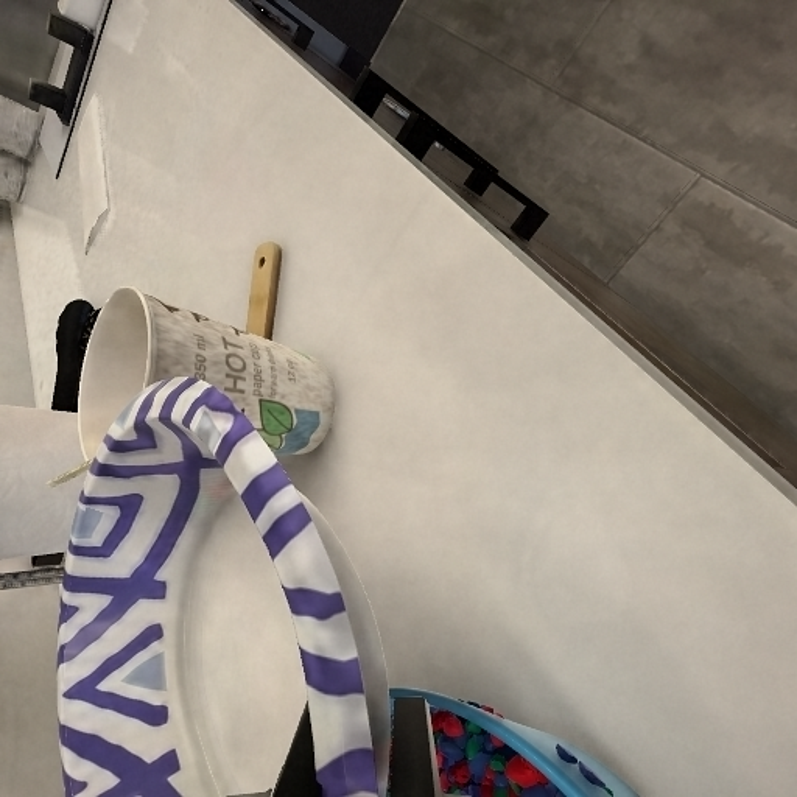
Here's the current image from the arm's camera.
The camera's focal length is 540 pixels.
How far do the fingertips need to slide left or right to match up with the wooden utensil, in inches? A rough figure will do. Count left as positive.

3

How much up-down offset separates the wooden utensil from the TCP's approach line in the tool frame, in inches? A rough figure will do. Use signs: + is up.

6

